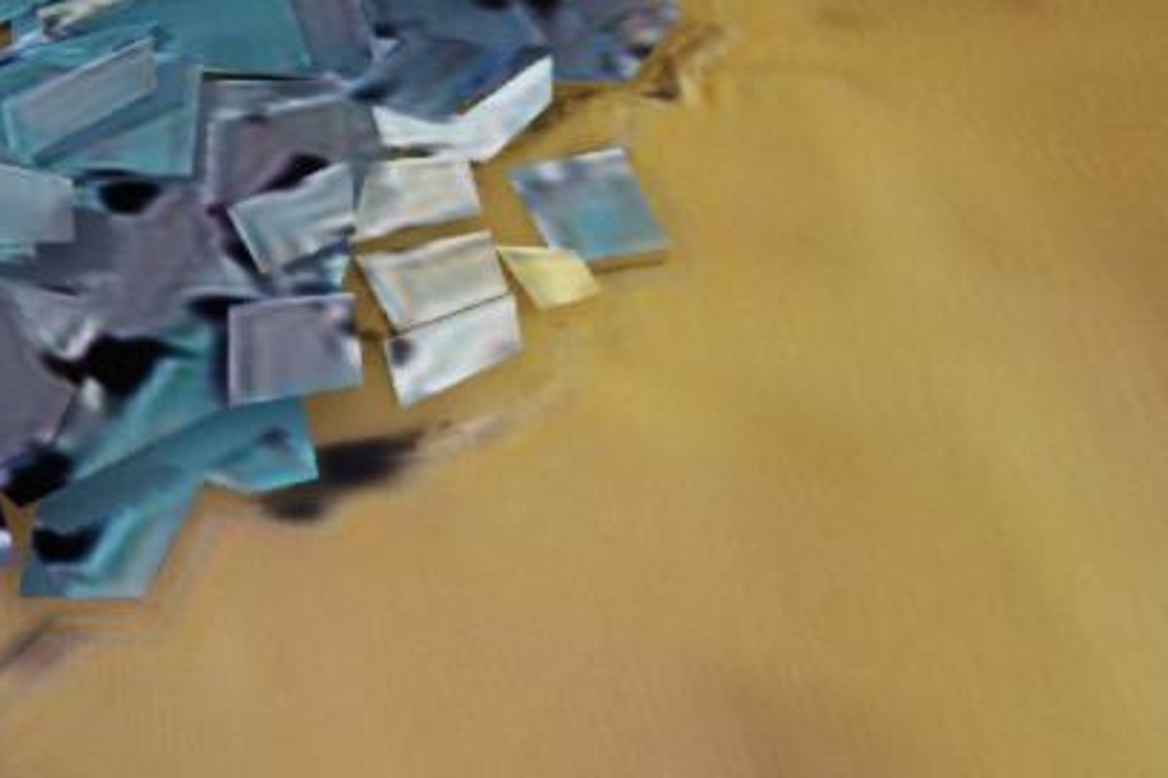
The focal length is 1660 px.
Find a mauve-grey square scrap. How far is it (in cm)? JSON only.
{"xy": [319, 340], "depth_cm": 35.9}
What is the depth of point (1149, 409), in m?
0.353
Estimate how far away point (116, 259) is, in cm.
37.9
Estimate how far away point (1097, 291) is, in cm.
37.4
